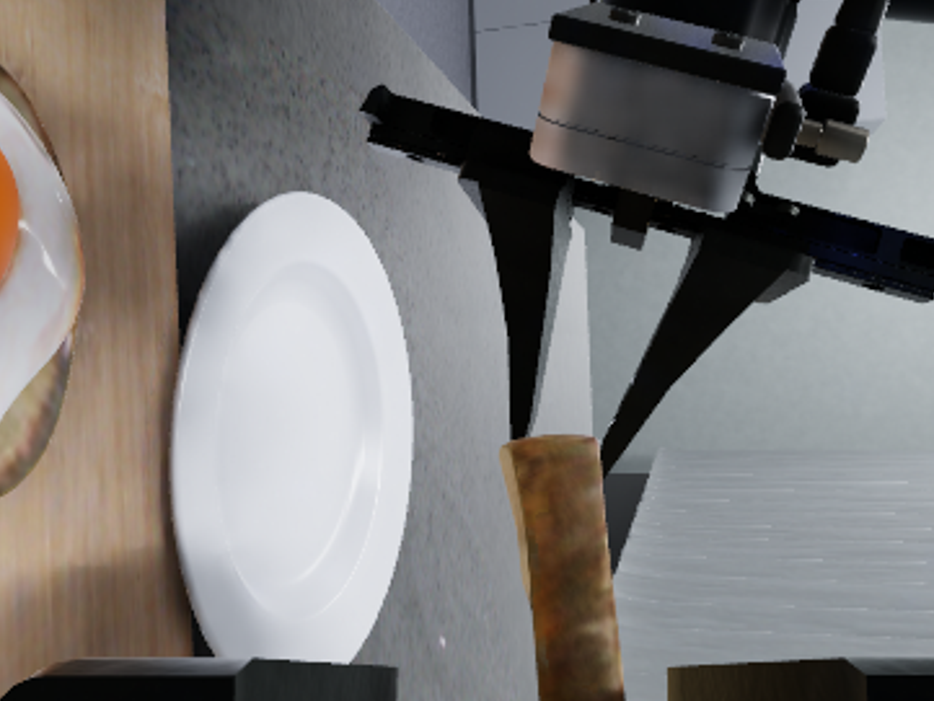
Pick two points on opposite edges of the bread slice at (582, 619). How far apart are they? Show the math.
Physical span ~ 1.5 cm
Edge pixels: (533, 625), (615, 616)
Span in the image = sqrt((615 - 533)**2 + (625 - 616)**2) = 82 px
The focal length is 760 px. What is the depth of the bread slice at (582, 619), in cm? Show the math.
Distance = focal length * physical span / span in the image = 760 * 1.5 / 82 = 13.9 cm
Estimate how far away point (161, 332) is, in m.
0.231
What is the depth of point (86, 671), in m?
0.091
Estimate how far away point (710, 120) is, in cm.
13.6
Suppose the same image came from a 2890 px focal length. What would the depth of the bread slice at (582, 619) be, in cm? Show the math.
Distance = focal length * physical span / span in the image = 2890 * 1.5 / 82 = 52.9 cm
